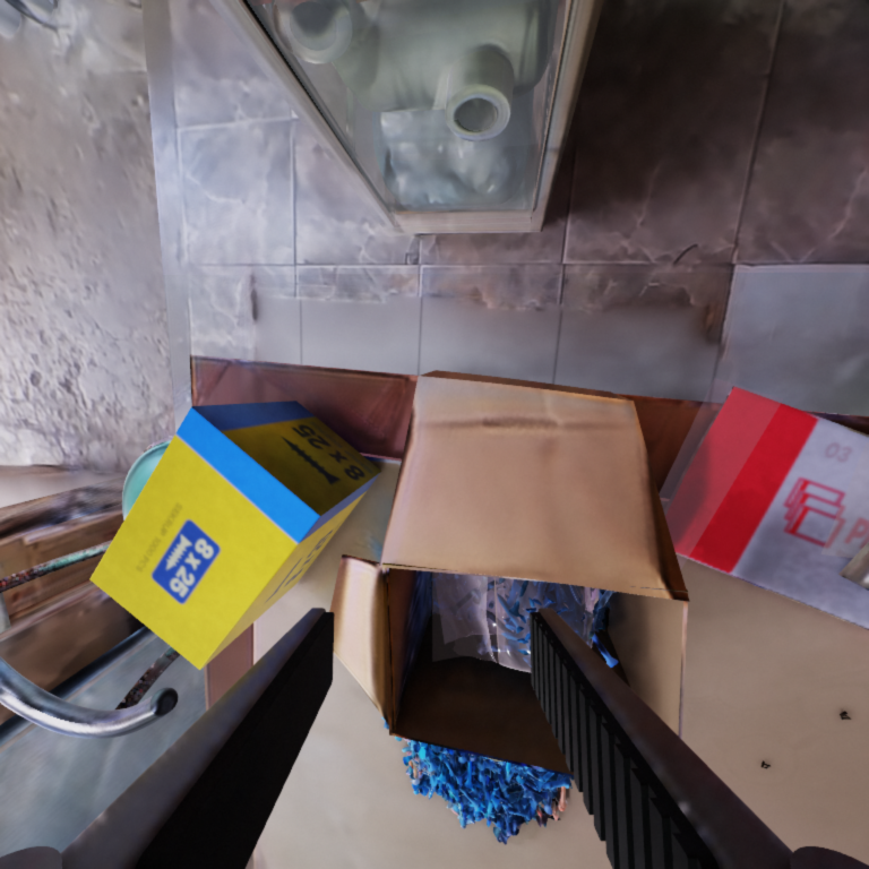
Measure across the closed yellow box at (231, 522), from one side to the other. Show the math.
Physical span ≈ 13.7 cm
Edges: (157, 465), (302, 577)
Span in pixels = √((302 − 157)² + (577 − 465)²) = 183 px
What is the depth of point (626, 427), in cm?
18.5
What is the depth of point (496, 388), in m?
0.21
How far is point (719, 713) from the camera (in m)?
0.25
